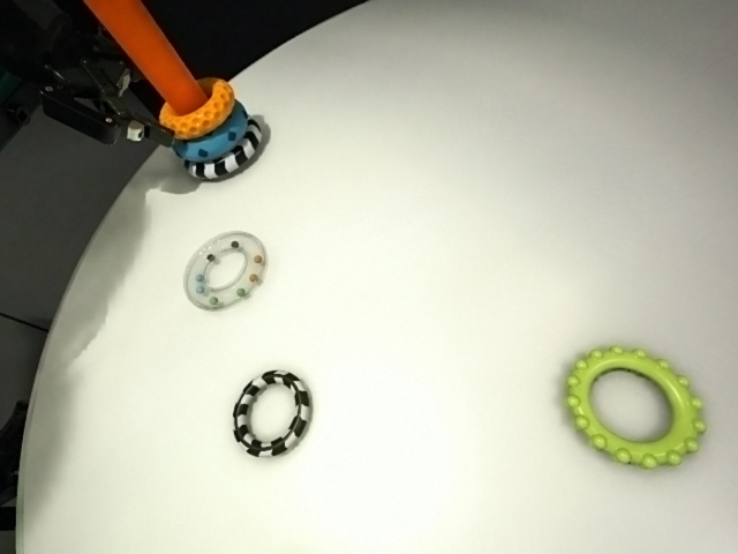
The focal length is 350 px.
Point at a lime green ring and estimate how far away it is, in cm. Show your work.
Pixel: (680, 423)
Edges: (610, 454), (661, 359)
Apparent size = sqrt((661 - 610)^2 + (454 - 359)^2) = 108 px
Actual size: about 6.4 cm
Distance from the camera = focal length * actual size / apparent size = 350 * 6.4 / 108 = 20.7 cm
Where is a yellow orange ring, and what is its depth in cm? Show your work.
Pixel: (216, 115)
Edges: (171, 129), (231, 86)
Apparent size = sqrt((231 - 171)^2 + (129 - 86)^2) = 74 px
Actual size: about 8.1 cm
Distance from the camera = focal length * actual size / apparent size = 350 * 8.1 / 74 = 38.3 cm
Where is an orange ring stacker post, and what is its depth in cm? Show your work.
Pixel: (180, 84)
Edges: (133, 61), (164, 35)
Apparent size = sqrt((164 - 133)^2 + (61 - 35)^2) = 40 px
Actual size: about 3.9 cm
Distance from the camera = focal length * actual size / apparent size = 350 * 3.9 / 40 = 34.1 cm
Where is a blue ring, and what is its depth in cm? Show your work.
Pixel: (238, 125)
Edges: (179, 157), (246, 114)
Apparent size = sqrt((246 - 179)^2 + (157 - 114)^2) = 80 px
Actual size: about 9.1 cm
Distance from the camera = focal length * actual size / apparent size = 350 * 9.1 / 80 = 39.8 cm
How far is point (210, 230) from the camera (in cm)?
38.3
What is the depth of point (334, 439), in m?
0.242
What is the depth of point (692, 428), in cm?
18.7
